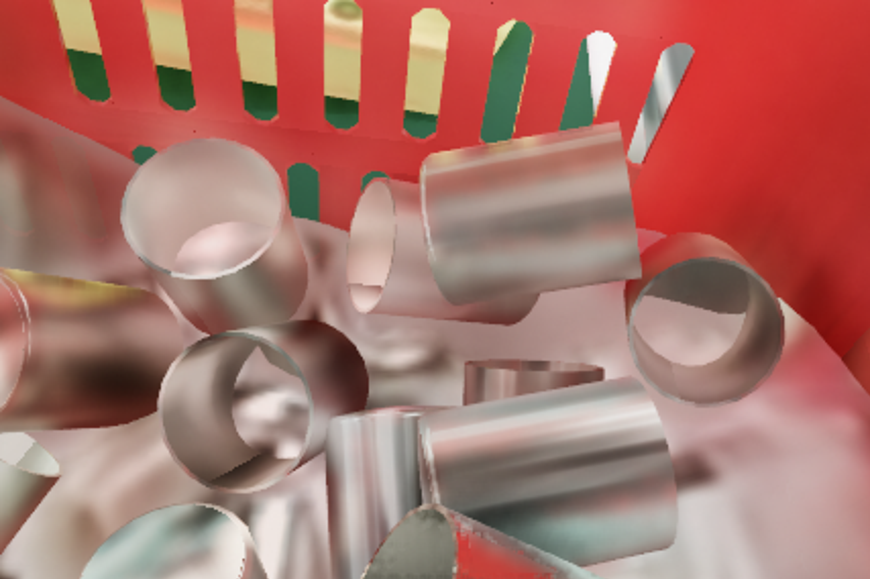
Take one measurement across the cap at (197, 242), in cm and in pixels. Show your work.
Real span ≈ 2.4 cm
Opposite edges: (141, 260), (291, 212)
Span in pixels = √((291 − 141)² + (260 − 212)²) = 157 px
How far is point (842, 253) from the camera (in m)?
0.15
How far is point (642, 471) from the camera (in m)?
0.11
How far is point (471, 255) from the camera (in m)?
0.13
